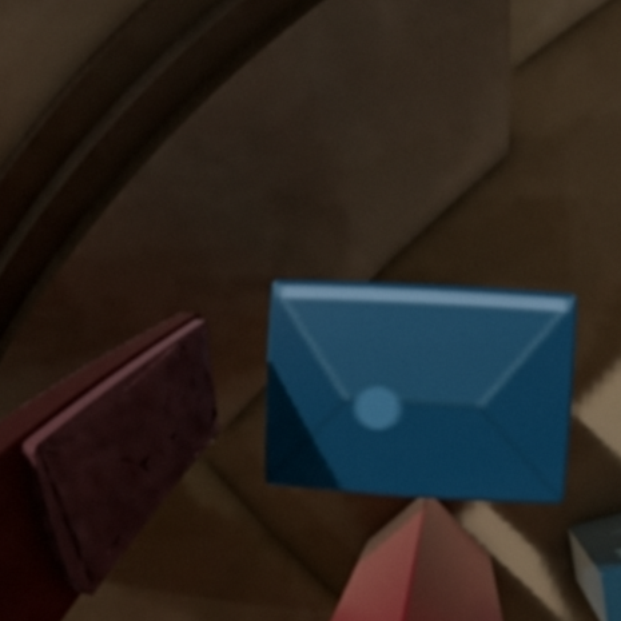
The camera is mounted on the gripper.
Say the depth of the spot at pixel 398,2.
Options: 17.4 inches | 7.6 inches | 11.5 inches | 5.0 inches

5.0 inches

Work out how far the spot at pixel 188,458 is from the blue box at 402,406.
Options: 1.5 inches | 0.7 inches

1.5 inches

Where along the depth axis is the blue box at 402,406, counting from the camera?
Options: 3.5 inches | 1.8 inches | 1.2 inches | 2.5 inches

3.5 inches

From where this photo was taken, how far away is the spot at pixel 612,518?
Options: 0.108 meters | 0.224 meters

0.224 meters

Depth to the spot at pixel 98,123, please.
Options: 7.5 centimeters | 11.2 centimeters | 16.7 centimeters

11.2 centimeters

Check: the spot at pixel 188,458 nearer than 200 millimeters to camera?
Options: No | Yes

Yes

